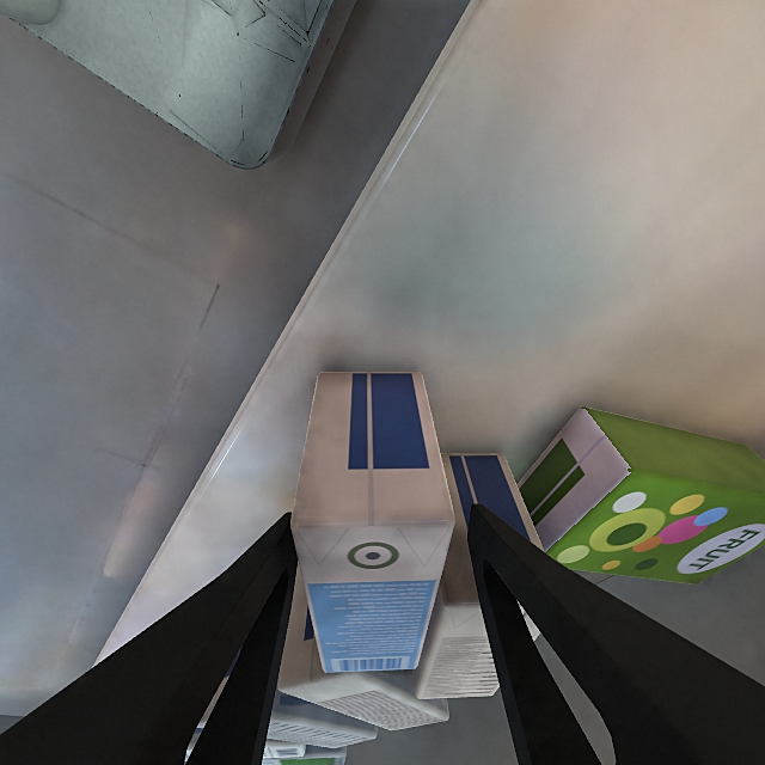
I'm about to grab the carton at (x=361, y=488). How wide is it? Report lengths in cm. 3.8 cm
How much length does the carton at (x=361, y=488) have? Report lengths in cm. 11.4 cm
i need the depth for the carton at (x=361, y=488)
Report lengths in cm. 8.8 cm
